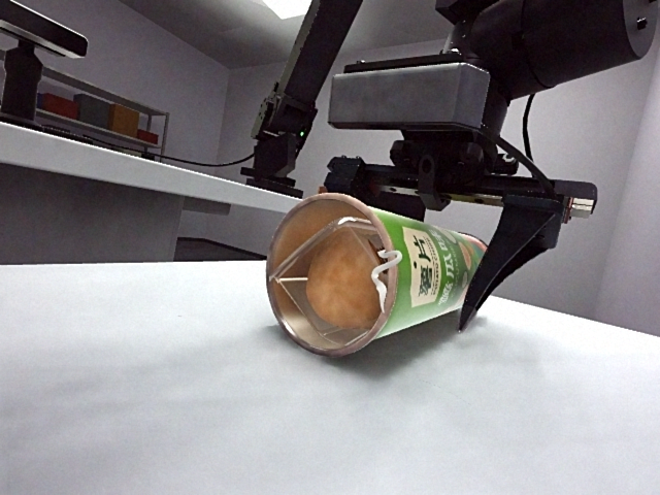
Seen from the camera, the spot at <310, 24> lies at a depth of 17.0 inches.
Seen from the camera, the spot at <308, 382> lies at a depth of 4.5 inches.
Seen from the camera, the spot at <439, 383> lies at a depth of 5.3 inches.
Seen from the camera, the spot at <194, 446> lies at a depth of 3.0 inches.
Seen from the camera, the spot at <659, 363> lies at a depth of 9.1 inches.
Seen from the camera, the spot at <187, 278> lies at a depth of 9.0 inches.
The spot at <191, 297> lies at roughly 7.4 inches from the camera.
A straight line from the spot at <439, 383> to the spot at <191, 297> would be 5.5 inches long.
